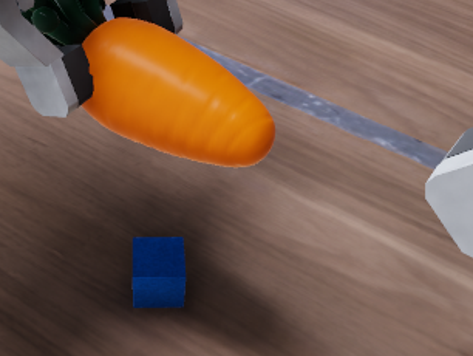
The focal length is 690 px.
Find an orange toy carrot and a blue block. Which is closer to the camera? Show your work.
Orange toy carrot: at (132, 61), depth ~ 21.0 cm
Blue block: at (159, 262), depth ~ 32.6 cm
Comparison: 21.0 < 32.6
Closer: orange toy carrot
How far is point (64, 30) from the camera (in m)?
0.225
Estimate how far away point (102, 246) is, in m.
0.364
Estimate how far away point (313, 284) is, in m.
0.351
